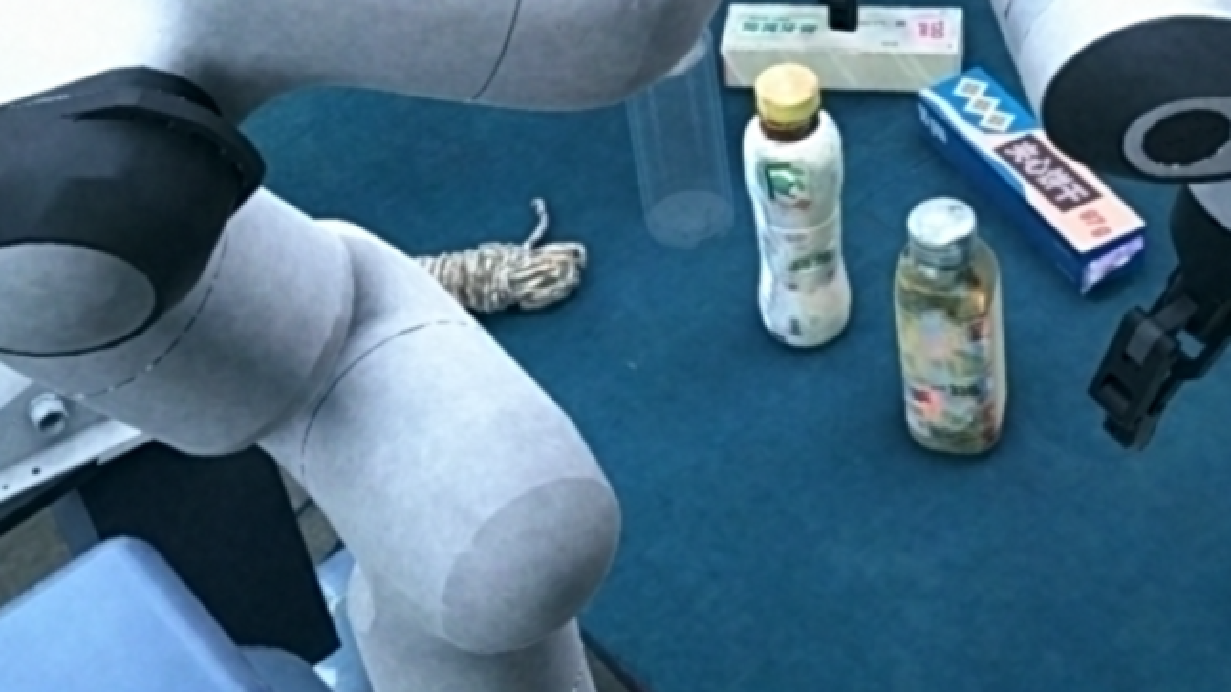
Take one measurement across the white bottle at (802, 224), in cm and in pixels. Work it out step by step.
Actual span ≈ 5.6 cm
Edges: (757, 228), (840, 221)
Span in the image = √((840 − 757)² + (228 − 221)²) = 83 px
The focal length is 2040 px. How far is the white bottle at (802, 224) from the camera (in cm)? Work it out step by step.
Distance = focal length × actual span / span in the image = 2040 × 5.6 / 83 = 137.6 cm
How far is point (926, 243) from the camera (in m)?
1.223
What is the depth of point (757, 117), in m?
1.326
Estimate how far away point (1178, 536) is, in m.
1.256
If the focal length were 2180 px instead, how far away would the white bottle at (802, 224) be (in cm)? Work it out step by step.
Distance = focal length × actual span / span in the image = 2180 × 5.6 / 83 = 147.1 cm
